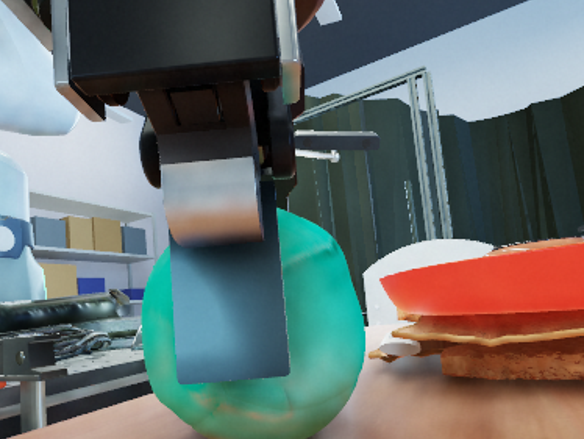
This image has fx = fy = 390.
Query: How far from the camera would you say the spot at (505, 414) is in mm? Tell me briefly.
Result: Its depth is about 104 mm.
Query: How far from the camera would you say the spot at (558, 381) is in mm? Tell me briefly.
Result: Its depth is about 137 mm.
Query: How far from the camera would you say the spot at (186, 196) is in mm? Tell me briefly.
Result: Its depth is about 63 mm.
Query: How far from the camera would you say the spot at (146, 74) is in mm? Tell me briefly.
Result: Its depth is about 54 mm.
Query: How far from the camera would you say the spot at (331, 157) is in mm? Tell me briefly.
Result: Its depth is about 831 mm.
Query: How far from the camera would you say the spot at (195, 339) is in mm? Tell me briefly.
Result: Its depth is about 69 mm.
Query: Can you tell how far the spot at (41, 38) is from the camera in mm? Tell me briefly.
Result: The depth is 192 mm.
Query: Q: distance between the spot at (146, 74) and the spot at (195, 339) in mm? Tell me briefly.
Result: ~44 mm
